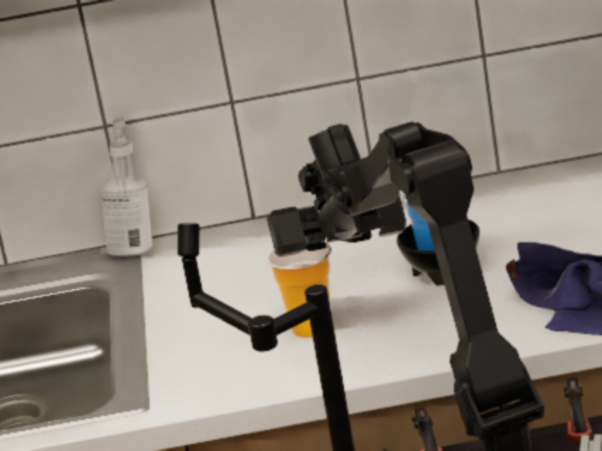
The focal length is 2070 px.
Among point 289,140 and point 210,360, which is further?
point 289,140

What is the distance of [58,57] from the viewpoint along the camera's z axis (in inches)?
125.79

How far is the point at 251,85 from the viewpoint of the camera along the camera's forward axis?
3.24 meters

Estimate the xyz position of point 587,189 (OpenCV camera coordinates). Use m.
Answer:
(0.448, -0.056, 3.230)

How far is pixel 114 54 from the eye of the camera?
3.20 metres

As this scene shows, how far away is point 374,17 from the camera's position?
3.22 metres

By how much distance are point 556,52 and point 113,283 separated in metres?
0.79

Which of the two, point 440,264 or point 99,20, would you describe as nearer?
point 440,264

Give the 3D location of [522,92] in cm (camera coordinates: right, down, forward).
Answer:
(35.3, -21.2, 329.0)

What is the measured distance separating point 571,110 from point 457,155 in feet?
3.09

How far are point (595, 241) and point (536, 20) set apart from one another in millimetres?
401

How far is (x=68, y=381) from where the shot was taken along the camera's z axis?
10.476ft

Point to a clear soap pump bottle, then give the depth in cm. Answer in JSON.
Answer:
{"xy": [124, 182], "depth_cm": 322.3}

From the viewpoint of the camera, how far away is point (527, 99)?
10.811 ft

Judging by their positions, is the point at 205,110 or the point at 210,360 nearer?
the point at 210,360

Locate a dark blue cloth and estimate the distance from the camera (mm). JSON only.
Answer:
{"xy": [597, 282], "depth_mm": 2838}

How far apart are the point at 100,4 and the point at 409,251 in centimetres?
62.7

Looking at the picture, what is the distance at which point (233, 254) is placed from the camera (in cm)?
322.0

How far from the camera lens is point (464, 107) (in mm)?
3291
